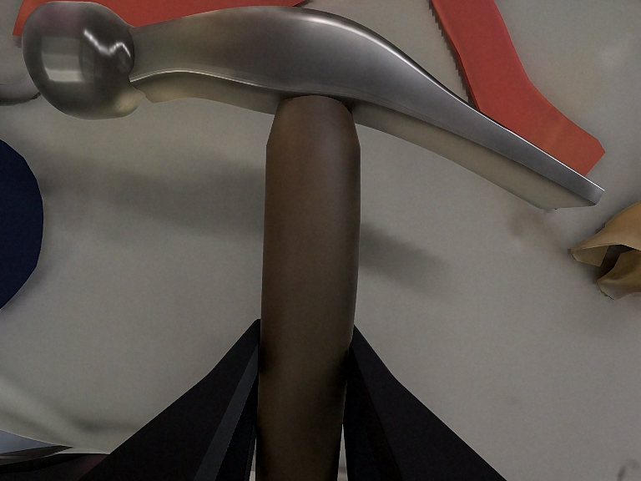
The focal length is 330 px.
[request] Of the hammer near (313, 197) and the surface at (498, 102), which is a longer way from the camera?
[reply] The surface at (498, 102).
[request] the depth at the surface at (352, 379), in m?
[reply] 0.083 metres.
[request] How far are the hammer near (313, 197) and the surface at (292, 350) from each other, in m?
[reply] 0.038 metres.
[request] From where this photo was taken, how far away is the surface at (234, 451), in m?
[reply] 0.084 metres.
